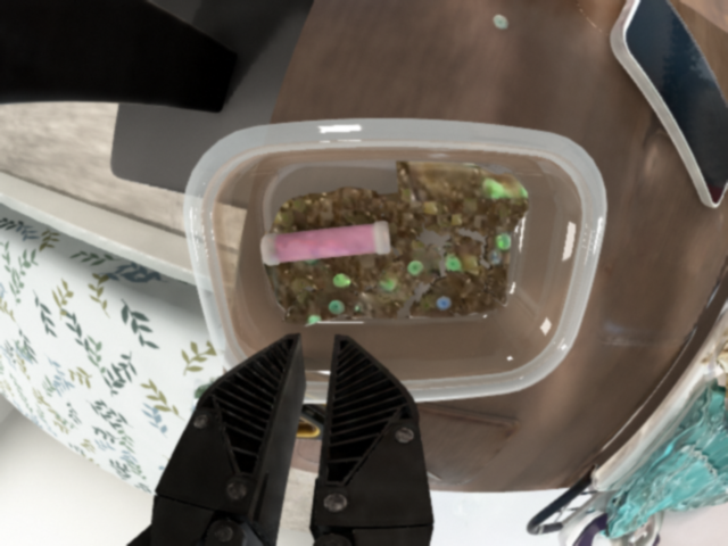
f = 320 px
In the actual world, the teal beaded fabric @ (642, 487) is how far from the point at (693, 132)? about 30.6 cm
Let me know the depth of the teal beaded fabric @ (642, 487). about 16.7 cm
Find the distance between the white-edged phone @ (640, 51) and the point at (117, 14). about 48.0 cm
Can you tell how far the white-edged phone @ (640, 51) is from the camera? about 9.6 cm
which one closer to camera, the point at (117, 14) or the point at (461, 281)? the point at (461, 281)
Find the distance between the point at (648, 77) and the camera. about 10.2 cm
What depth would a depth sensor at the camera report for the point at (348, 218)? about 14.1 cm
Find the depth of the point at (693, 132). about 11.0 cm
